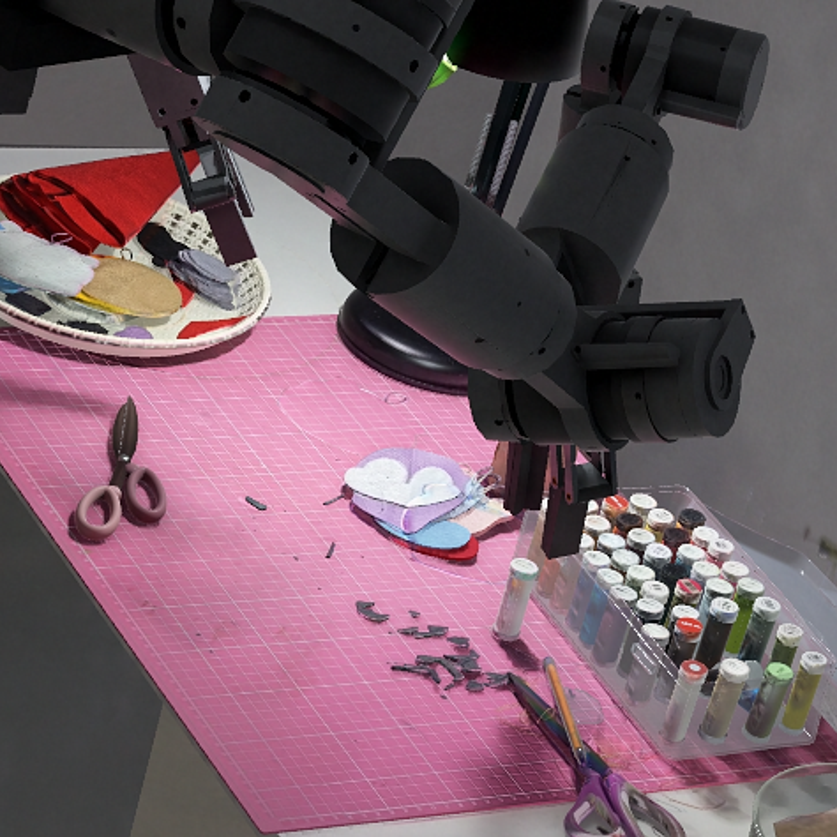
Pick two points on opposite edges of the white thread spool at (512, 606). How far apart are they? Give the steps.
Physical span ≈ 5.7 cm
Endpoints: (503, 639), (526, 559)
Apparent span = √((526 − 503)² + (639 − 559)²) = 83 px
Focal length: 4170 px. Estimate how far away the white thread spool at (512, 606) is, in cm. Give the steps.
Depth = focal length × physical span / apparent span = 4170 × 5.7 / 83 = 286.4 cm
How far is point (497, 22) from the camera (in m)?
2.740
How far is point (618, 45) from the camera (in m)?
2.509
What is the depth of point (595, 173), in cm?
239.6
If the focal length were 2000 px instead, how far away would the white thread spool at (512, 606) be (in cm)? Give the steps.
Depth = focal length × physical span / apparent span = 2000 × 5.7 / 83 = 137.3 cm
